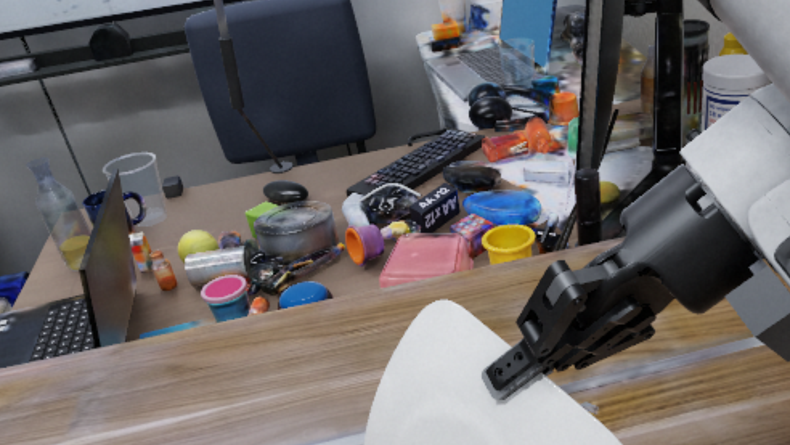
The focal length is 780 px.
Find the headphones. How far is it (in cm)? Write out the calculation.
Location: (484, 103)
Edge pixels: (469, 104), (549, 112)
Size in pixels = √((549 - 469)² + (112 - 104)²) = 80 px
Actual size ≈ 18.3 cm
Distance = focal length · actual size / size in pixels = 780 · 18.3 / 80 = 178.4 cm
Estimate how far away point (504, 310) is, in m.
0.927
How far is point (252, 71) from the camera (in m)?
2.022
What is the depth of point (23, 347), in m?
1.216
